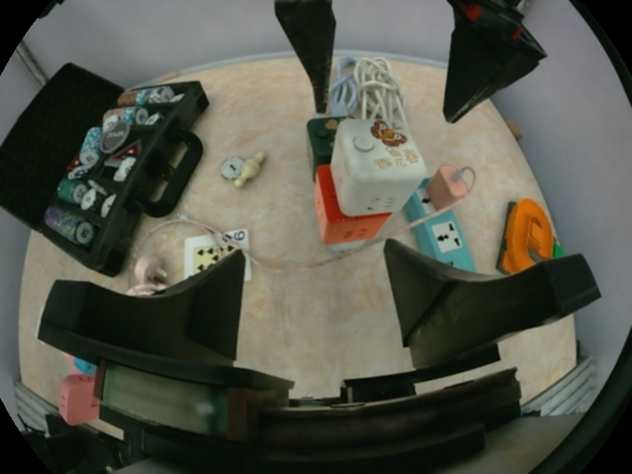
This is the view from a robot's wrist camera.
When the spot at 160,264 and the white cube socket at 364,151 are compared by camera distance, the farther is the spot at 160,264.
Seen from the camera, the bundled white cord at 369,84 lies at a depth of 31.3 centimeters.
distance from the green poker chip roll at 69,187 to the coiled blue cable at 339,109 is roughly 43.7 centimeters
Looking at the green poker chip roll at 69,187 and the spot at 350,177, the camera sits closer to the spot at 350,177.
Of the spot at 439,323 and the spot at 43,243, the one nearer the lens is the spot at 439,323.
The camera sees the spot at 531,68 at a depth of 7.3 centimeters.
